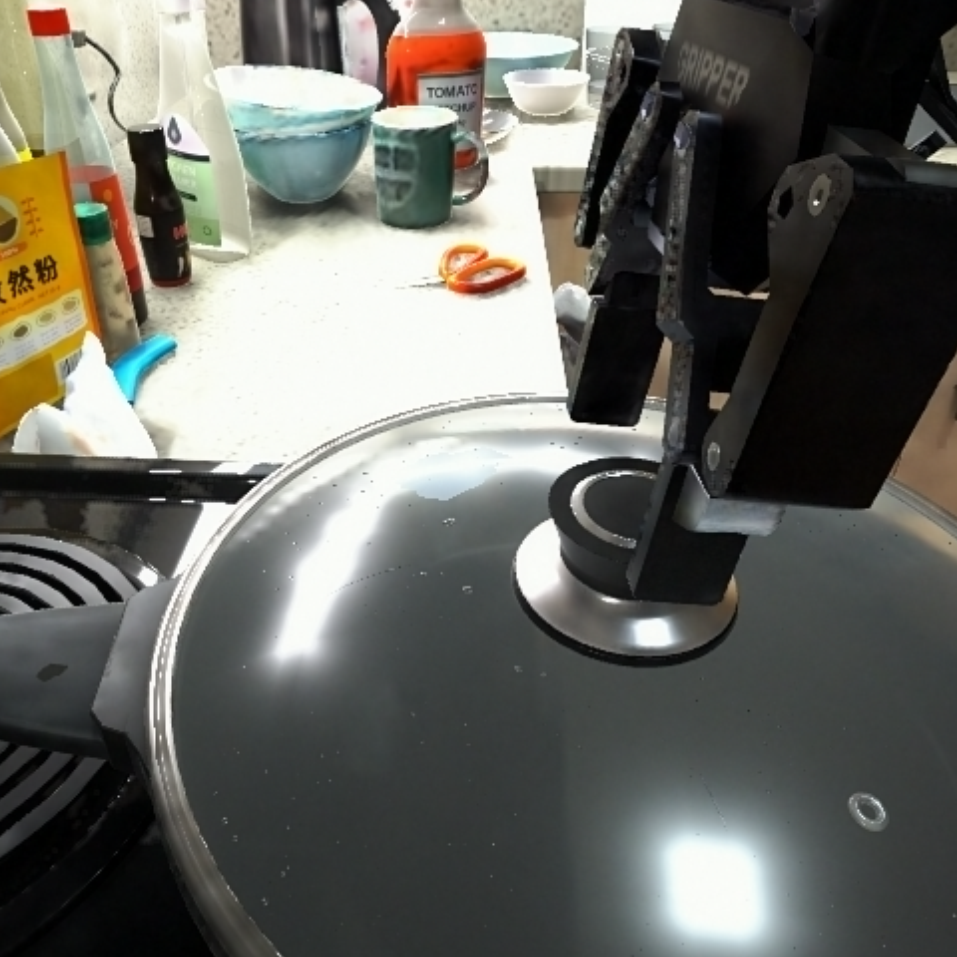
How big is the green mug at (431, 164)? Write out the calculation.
Physical size ≈ 13.3 cm
Edges: (431, 105), (431, 227)
Size in the image = 227 − 105 = 122 px
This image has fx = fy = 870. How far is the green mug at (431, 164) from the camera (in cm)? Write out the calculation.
Distance from the camera = focal length × physical size / size in the image = 870 × 13.3 / 122 = 94.8 cm
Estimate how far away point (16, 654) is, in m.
0.255
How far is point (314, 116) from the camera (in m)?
0.903
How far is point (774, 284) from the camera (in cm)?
13.5
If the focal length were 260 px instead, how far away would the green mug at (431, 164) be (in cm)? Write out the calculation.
Distance from the camera = focal length × physical size / size in the image = 260 × 13.3 / 122 = 28.3 cm
